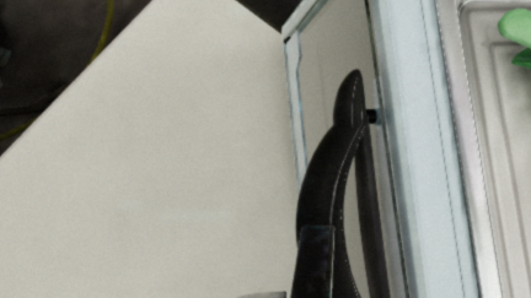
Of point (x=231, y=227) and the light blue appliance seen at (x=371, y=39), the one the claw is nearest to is the light blue appliance.
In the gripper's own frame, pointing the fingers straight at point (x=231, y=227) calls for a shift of 104 mm to the left and 109 mm down.
